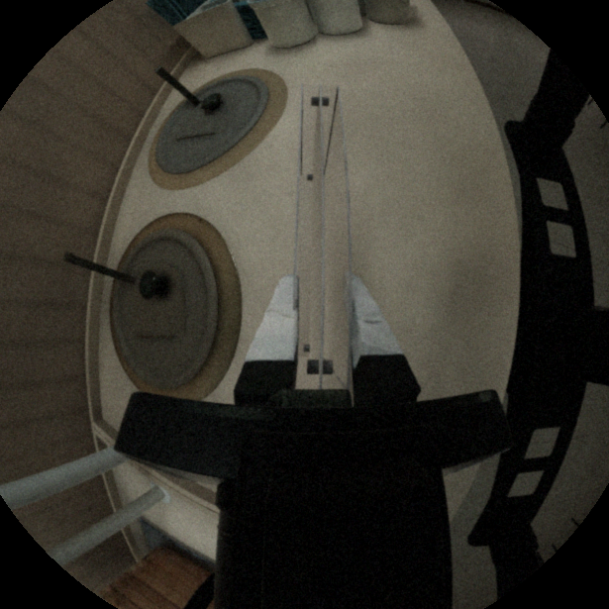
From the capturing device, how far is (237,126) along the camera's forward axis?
31.3 centimetres

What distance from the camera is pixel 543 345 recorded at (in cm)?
22.8

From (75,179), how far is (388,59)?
24.14 inches

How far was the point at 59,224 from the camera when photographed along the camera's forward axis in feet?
0.891

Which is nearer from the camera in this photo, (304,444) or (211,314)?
(304,444)

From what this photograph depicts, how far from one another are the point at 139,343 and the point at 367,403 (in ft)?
1.299

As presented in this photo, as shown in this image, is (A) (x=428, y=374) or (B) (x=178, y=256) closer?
(A) (x=428, y=374)

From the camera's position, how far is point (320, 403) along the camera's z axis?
0.053 metres

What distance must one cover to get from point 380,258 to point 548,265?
27.6cm

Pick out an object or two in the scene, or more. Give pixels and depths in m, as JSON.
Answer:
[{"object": "grey lid", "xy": [167, 342], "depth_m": 0.318}, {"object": "white jar", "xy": [282, 34], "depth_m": 0.269}, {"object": "black ladle handle", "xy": [192, 99], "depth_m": 0.333}]

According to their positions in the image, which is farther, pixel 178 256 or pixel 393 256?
pixel 178 256

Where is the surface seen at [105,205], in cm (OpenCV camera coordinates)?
(-41.4, -20.6, 36.4)

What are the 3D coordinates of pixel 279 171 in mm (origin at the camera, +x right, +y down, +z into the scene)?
(-32, -176, 292)

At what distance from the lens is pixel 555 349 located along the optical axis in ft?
0.715

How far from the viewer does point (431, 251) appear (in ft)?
0.796

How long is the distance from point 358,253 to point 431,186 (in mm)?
126

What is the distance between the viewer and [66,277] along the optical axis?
0.309 m

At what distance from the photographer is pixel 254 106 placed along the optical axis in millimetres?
308
